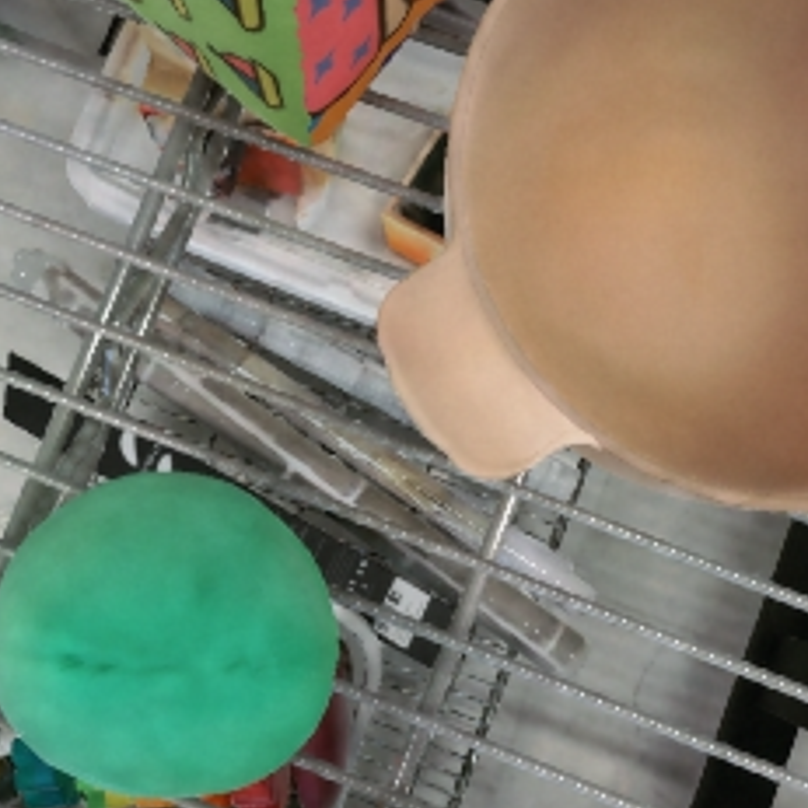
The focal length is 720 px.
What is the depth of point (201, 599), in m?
0.127
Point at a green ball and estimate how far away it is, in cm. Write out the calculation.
Location: (197, 631)
Edges: (160, 472), (160, 797)
Size in pixels = 797 - 472 = 325 px
Actual size ≈ 6.1 cm
Depth = focal length · actual size / size in pixels = 720 · 6.1 / 325 = 13.5 cm
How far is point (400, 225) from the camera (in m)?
0.553
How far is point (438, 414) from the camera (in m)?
0.125
